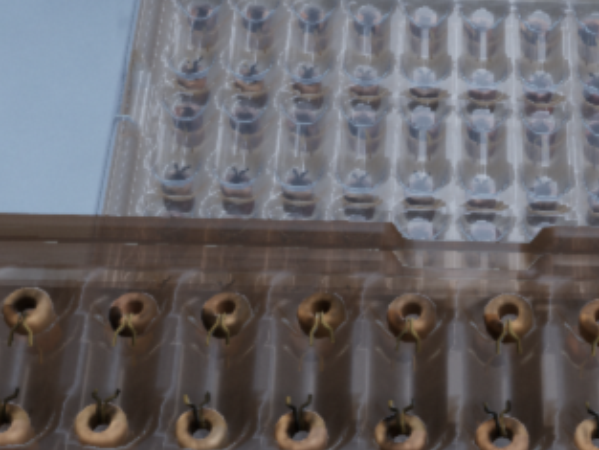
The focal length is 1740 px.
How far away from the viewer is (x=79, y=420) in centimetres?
31.8

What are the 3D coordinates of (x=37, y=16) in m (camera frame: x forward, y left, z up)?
(0.585, 0.088, 0.070)

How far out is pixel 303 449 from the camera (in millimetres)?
313

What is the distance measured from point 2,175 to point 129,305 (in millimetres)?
211

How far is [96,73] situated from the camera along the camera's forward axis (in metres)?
0.567

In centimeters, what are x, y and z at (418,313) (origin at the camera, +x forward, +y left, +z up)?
(33.7, -2.3, -1.7)

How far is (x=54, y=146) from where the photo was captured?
54.6 cm

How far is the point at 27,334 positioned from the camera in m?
0.335

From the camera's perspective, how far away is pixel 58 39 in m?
0.578

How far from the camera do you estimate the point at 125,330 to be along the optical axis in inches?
13.13

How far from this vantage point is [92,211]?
1.733 feet

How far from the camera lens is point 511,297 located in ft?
1.098

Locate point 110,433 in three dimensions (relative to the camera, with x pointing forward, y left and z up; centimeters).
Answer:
(31.6, 3.4, -3.8)

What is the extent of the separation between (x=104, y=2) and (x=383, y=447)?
0.310 meters
